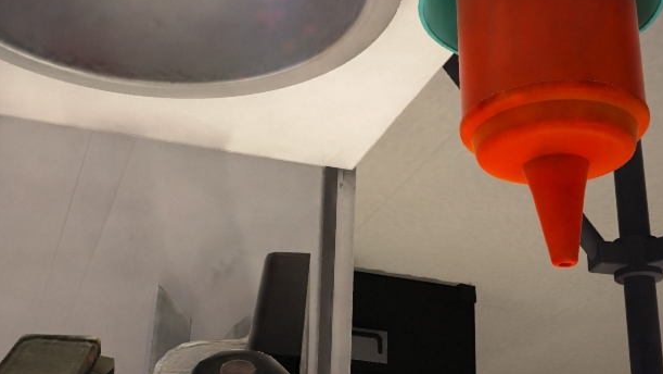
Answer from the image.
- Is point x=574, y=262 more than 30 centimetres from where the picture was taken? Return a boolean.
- false
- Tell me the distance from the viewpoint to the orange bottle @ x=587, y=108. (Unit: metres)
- 0.175 metres from the camera.
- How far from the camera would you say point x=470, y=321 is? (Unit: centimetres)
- Depth: 208.5 centimetres.
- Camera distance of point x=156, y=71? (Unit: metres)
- 0.373 metres.
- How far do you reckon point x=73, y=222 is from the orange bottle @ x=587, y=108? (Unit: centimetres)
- Around 27.2 centimetres, point to point.
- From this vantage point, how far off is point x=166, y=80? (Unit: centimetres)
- Somewhere near 37.2 centimetres.
